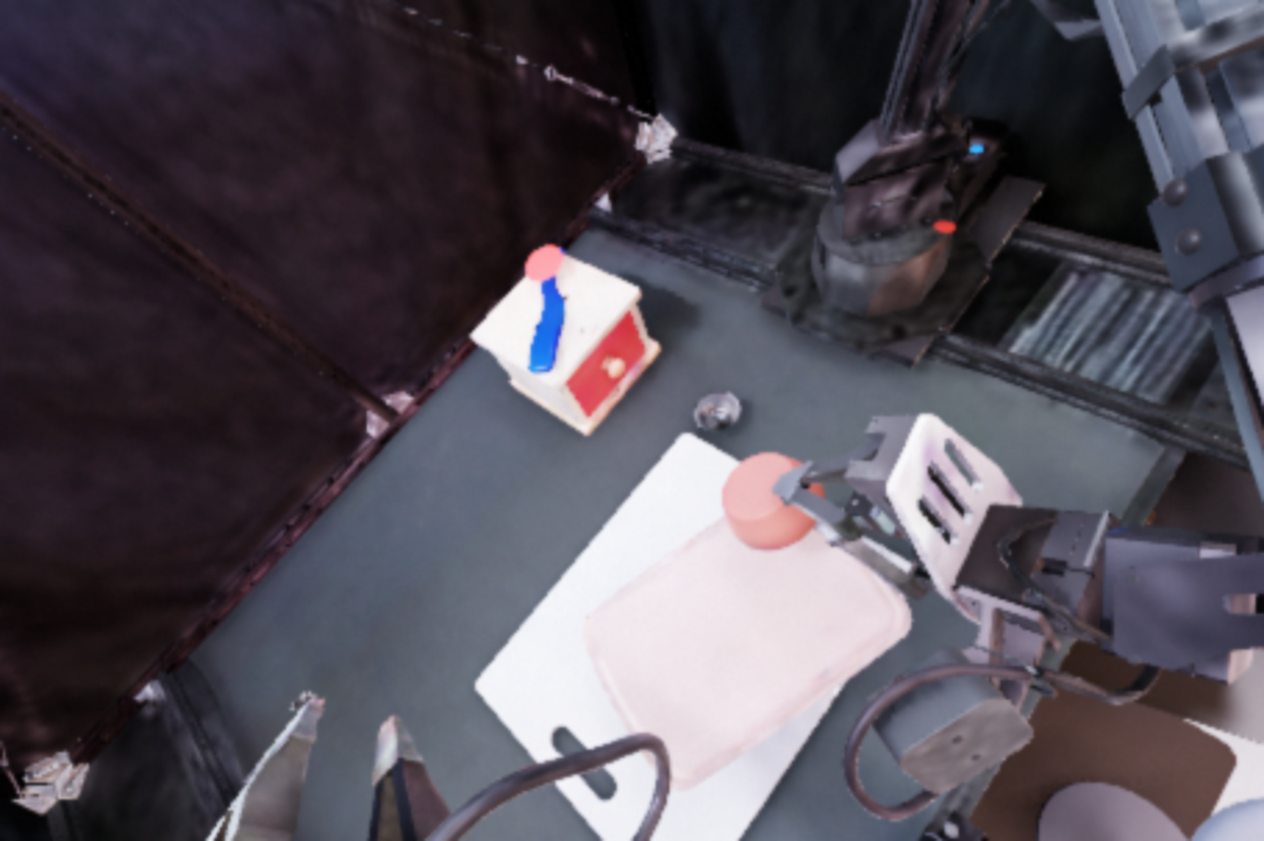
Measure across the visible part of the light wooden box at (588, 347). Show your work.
Actual span ≈ 18.3 cm
Edges: (515, 286), (632, 385)
Span in pixels = √((632 - 515)² + (385 - 286)²) = 153 px
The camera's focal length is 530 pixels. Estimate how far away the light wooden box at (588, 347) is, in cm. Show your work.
Depth = focal length · actual span / span in pixels = 530 · 18.3 / 153 = 63.4 cm
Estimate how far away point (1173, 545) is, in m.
0.184
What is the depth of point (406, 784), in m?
0.243
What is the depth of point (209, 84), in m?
0.456
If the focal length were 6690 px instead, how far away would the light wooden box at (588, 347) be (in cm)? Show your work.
Depth = focal length · actual span / span in pixels = 6690 · 18.3 / 153 = 800.2 cm
